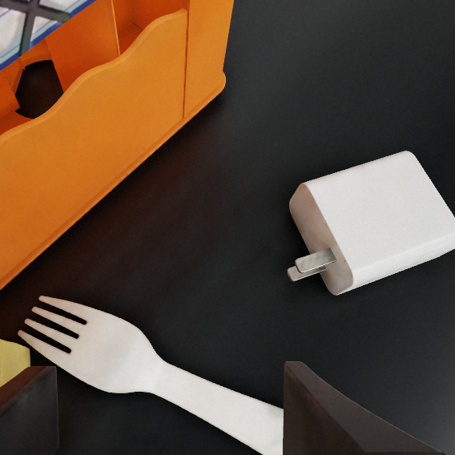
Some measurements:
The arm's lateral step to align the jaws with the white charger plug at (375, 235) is 7.6 cm to the right.
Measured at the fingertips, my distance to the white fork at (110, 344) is 5.5 cm.
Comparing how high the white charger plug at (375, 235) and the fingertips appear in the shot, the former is higher.
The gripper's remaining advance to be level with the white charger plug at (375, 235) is 5.9 cm.
